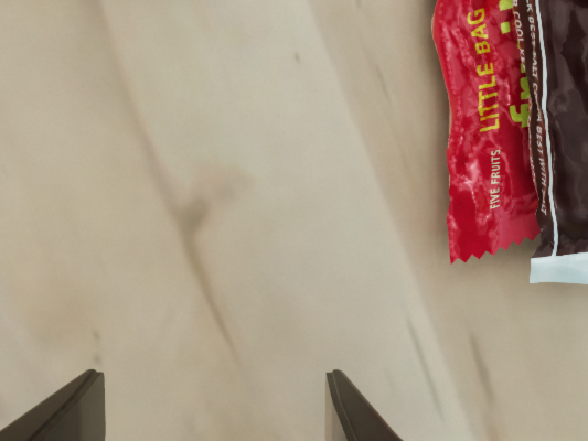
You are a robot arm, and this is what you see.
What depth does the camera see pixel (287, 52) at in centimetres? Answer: about 14.8 centimetres
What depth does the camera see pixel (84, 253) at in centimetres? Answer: about 16.3 centimetres
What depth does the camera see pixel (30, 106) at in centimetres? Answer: about 15.3 centimetres
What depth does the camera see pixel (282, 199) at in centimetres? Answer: about 15.7 centimetres
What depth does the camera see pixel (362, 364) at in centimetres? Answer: about 16.8 centimetres
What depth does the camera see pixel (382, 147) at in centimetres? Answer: about 15.3 centimetres
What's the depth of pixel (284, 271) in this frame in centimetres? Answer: about 16.2 centimetres
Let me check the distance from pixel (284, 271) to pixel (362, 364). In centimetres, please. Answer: about 3.0 centimetres
